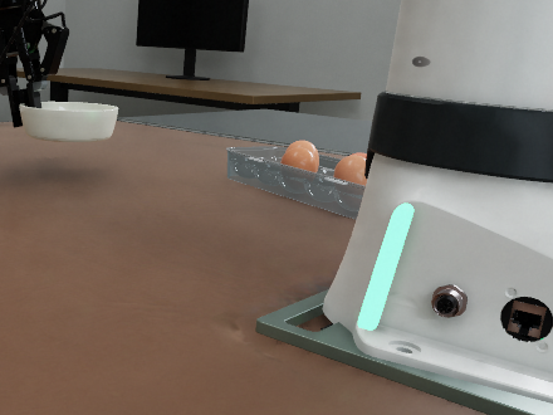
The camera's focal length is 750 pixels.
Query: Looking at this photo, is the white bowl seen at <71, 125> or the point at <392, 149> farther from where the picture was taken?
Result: The white bowl seen at <71, 125>
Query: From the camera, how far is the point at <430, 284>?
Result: 43.3 cm
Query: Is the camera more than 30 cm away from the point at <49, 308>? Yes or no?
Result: Yes
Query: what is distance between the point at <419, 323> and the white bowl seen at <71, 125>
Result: 51.9 cm
